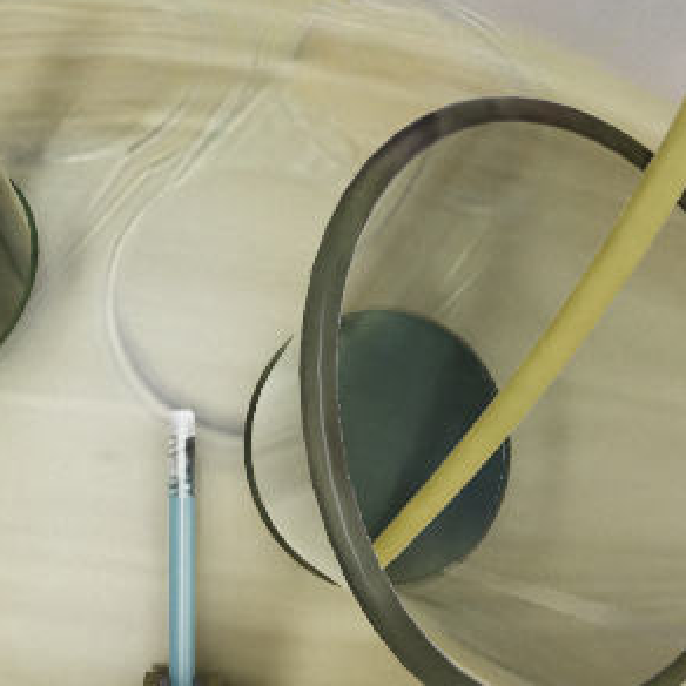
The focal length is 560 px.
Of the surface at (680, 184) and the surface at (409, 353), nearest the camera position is the surface at (680, 184).
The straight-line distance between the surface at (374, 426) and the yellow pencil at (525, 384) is 6.5 centimetres.
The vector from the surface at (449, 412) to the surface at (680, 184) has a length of 10.4 centimetres.
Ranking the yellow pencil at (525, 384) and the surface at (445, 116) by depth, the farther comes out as the yellow pencil at (525, 384).
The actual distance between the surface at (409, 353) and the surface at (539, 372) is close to 7.0 centimetres.
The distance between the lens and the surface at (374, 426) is 16.2 centimetres.
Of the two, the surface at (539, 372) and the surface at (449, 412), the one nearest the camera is the surface at (539, 372).
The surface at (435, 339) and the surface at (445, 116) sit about 10.5 centimetres from each other.
